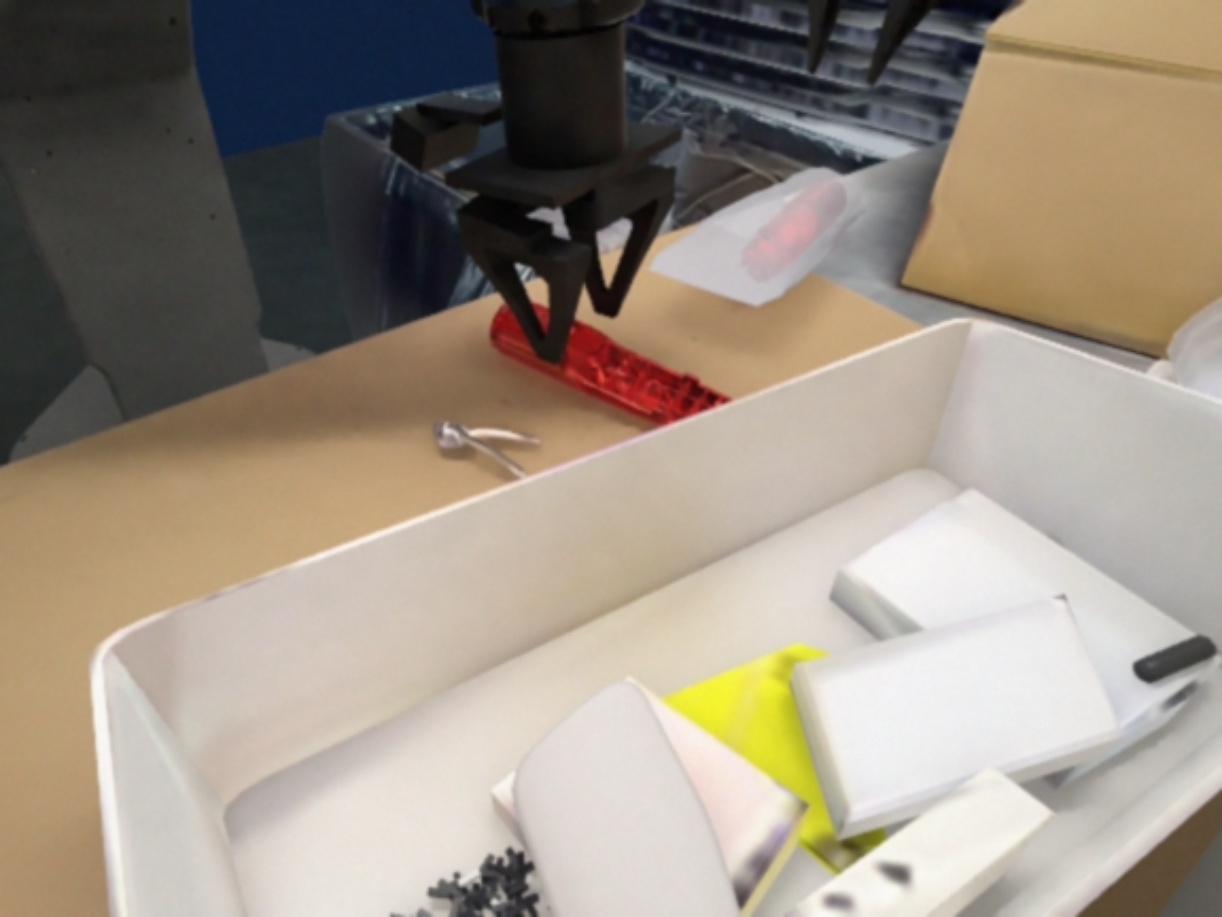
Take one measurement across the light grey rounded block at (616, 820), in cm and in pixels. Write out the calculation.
True size ≈ 5.1 cm
Edge pixels: (530, 851), (697, 792)
Size in pixels = √((697 - 530)² + (851 - 792)²) = 177 px
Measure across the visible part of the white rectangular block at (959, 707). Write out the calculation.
True size ≈ 9.8 cm
Edge pixels: (810, 753), (1094, 666)
Size in pixels = √((1094 - 810)² + (753 - 666)²) = 297 px
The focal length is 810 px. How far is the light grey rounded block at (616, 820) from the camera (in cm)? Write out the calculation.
Distance from the camera = focal length × true size / size in pixels = 810 × 5.1 / 177 = 23.3 cm
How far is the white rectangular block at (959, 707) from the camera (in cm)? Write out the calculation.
Distance from the camera = focal length × true size / size in pixels = 810 × 9.8 / 297 = 26.7 cm
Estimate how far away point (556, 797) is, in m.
0.238
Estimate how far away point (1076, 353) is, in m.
0.333
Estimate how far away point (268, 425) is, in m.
0.431
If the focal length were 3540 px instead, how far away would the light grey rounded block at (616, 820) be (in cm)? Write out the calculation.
Distance from the camera = focal length × true size / size in pixels = 3540 × 5.1 / 177 = 102.0 cm
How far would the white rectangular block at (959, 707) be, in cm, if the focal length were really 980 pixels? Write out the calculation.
Distance from the camera = focal length × true size / size in pixels = 980 × 9.8 / 297 = 32.3 cm
